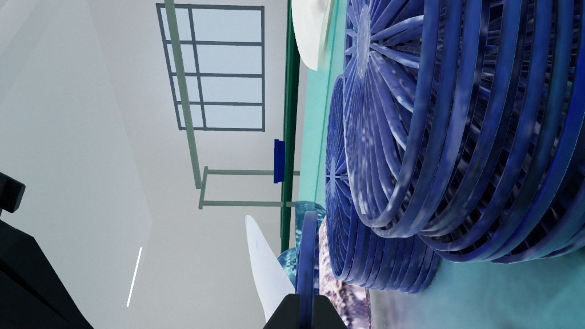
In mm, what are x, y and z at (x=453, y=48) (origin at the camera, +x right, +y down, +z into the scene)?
(39, -28, 117)

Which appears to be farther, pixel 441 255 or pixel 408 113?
pixel 441 255

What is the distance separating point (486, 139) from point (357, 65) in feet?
0.290

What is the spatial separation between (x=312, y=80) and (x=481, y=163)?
1.129m

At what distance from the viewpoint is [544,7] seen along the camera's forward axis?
0.113 metres

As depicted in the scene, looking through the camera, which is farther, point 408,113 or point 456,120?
point 408,113

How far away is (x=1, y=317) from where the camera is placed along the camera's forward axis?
18.4cm

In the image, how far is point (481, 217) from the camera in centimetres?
14.2

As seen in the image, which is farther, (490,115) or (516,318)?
(516,318)

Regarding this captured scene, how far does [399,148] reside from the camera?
0.150 metres

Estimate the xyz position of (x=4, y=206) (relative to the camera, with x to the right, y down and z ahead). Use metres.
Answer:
(-0.143, 0.021, 0.239)

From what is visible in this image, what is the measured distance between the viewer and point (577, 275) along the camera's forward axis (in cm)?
15.3

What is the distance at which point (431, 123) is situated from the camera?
0.137 metres

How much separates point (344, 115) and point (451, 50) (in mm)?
133

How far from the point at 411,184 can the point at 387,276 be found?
0.150m

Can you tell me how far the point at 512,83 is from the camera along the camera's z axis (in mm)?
120

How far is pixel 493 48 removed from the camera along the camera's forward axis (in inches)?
4.64
